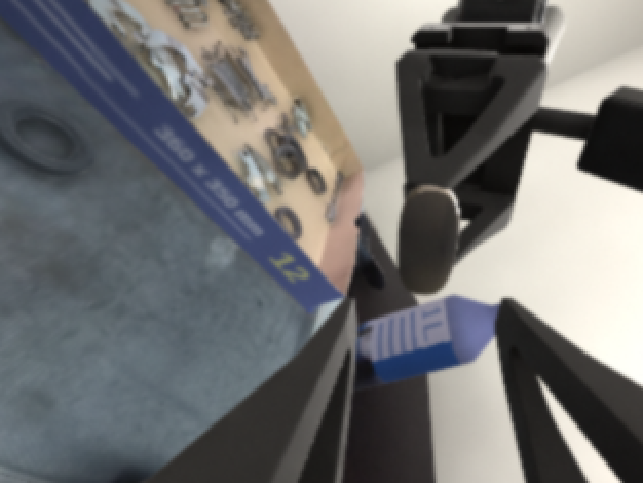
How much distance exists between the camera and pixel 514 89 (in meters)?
0.117

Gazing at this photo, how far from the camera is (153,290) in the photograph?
0.256 m

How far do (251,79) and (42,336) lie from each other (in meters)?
0.383

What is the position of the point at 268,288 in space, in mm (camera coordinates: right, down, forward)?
(-44, 53, 353)

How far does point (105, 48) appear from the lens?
0.252m

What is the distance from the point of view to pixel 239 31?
51.8 cm

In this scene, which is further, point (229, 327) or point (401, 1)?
point (401, 1)

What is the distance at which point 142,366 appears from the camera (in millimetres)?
229

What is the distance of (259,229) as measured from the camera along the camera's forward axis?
323mm

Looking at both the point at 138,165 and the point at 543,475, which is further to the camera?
the point at 138,165

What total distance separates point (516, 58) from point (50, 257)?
0.259 metres

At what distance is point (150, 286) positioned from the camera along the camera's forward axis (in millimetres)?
257

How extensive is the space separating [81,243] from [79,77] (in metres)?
0.117

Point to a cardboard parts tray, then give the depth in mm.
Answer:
(220, 188), 303 mm

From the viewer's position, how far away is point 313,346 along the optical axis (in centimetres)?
7.2

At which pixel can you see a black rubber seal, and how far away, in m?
(83, 146), 0.253 m

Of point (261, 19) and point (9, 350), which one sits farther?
point (261, 19)

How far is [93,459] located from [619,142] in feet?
1.044

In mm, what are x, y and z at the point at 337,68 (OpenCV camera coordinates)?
(150, -920, 1843)
